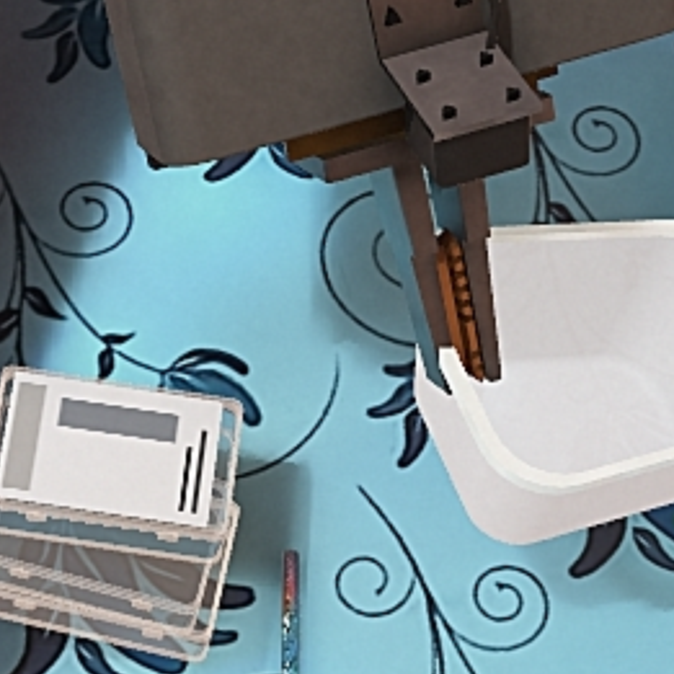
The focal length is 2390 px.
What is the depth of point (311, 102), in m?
0.575
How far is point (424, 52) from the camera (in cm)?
57.3
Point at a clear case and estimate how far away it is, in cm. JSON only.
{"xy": [29, 582], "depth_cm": 65.4}
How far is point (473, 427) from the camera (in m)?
0.609
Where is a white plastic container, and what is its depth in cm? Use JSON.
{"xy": [652, 303], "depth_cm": 67.8}
